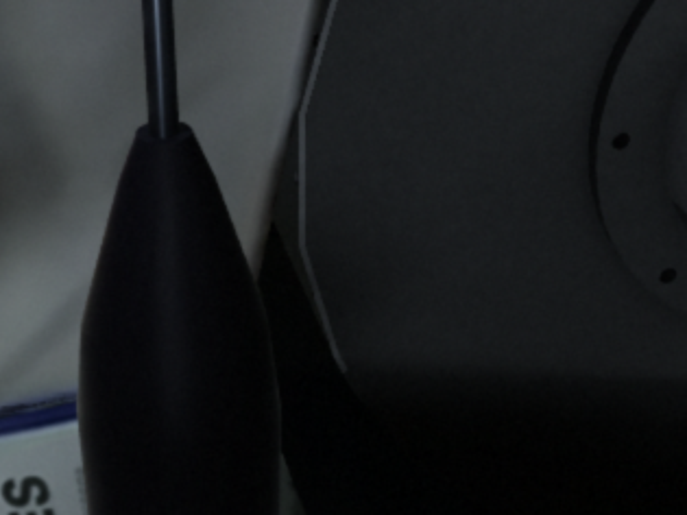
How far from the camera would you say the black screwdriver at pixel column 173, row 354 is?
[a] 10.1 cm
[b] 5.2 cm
[a]
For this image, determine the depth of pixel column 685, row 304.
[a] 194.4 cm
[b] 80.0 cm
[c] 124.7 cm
[b]
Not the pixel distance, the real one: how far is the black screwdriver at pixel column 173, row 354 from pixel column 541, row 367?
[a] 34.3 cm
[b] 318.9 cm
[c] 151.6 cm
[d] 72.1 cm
[d]
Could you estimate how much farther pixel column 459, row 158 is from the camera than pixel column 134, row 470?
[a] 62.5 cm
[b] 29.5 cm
[a]
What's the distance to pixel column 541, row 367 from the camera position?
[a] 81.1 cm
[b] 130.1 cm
[a]
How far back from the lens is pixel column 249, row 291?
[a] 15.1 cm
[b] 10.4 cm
[b]
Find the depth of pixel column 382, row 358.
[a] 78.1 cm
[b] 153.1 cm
[a]
